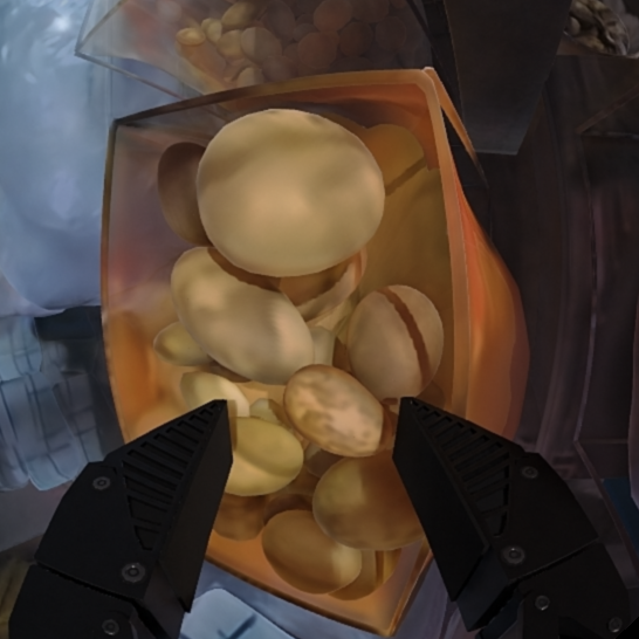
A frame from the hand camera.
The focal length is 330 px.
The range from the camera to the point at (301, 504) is 19.8 centimeters.
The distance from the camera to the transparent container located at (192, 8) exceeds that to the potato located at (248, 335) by 2.7 centimeters.
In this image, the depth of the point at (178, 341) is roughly 18.5 centimeters.
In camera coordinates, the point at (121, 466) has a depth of 6.8 centimeters.
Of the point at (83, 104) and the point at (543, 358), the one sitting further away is the point at (543, 358).
